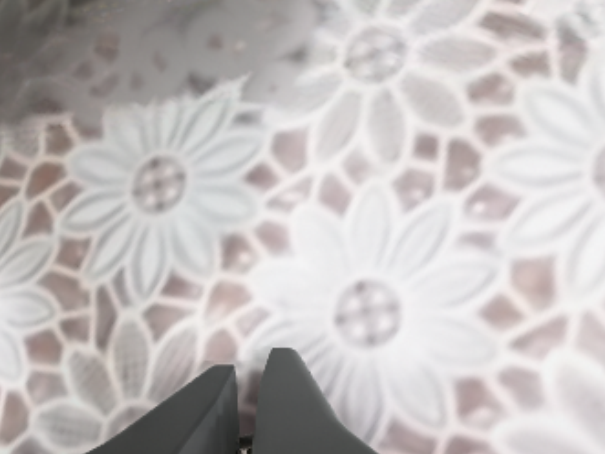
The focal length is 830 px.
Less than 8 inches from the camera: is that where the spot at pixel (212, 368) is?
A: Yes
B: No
A
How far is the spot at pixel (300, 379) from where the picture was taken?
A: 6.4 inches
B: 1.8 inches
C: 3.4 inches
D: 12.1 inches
C
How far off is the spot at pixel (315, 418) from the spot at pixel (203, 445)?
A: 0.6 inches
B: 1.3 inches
A
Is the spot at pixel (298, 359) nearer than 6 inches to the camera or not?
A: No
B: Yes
B
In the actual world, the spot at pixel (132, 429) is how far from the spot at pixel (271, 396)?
0.5 inches
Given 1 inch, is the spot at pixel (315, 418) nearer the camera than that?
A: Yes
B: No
B
